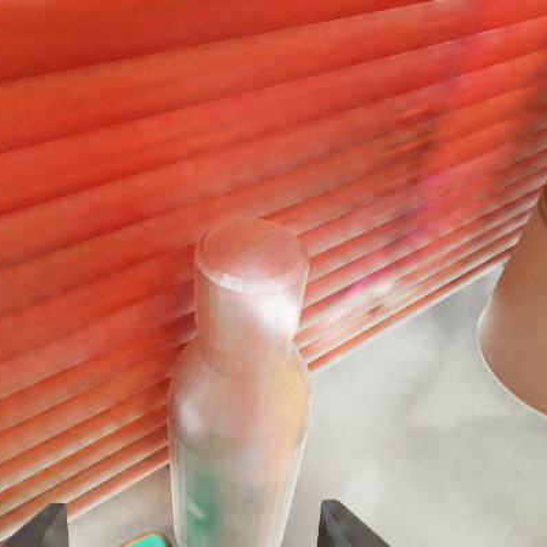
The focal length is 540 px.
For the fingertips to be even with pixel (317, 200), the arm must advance 5cm.
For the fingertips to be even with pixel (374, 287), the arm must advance 9cm.
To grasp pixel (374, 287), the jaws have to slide right.
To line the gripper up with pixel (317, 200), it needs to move 3cm right.
